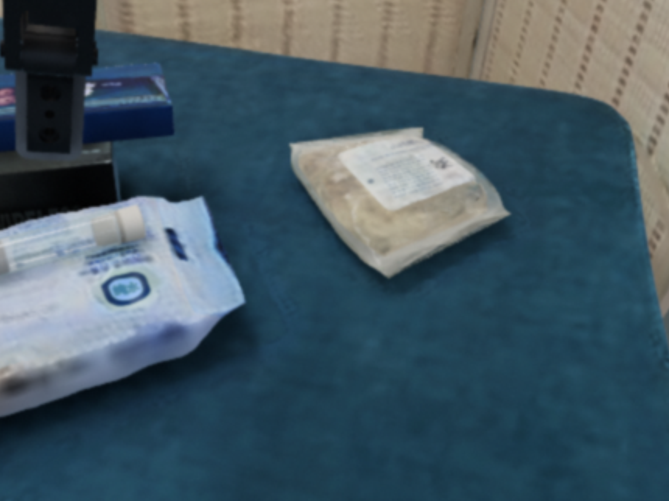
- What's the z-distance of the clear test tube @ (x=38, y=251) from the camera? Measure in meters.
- approx. 0.411 m
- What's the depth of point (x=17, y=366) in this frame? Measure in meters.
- approx. 0.386 m
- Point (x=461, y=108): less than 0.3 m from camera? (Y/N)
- N
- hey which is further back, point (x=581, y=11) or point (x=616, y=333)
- point (x=581, y=11)
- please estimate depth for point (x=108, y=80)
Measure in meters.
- approx. 0.496 m
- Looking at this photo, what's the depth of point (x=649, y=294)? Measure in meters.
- approx. 0.523 m
